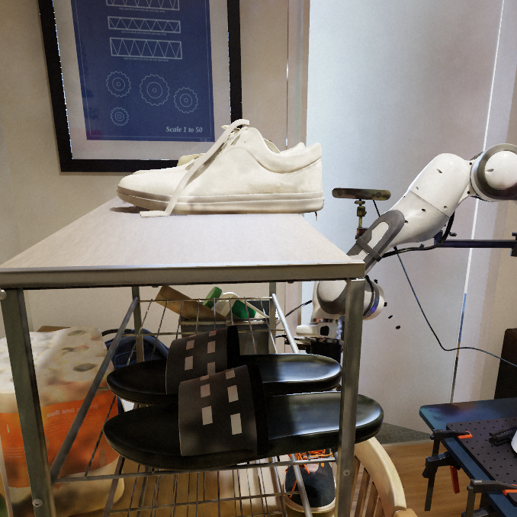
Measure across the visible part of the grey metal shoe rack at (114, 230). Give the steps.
Real span ≈ 29.7 cm
Edges: (24, 447), (354, 447)
Apparent span = 354 - 24 = 330 px
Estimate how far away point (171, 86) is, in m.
1.747
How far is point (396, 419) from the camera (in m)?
2.784
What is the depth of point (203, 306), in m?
1.106
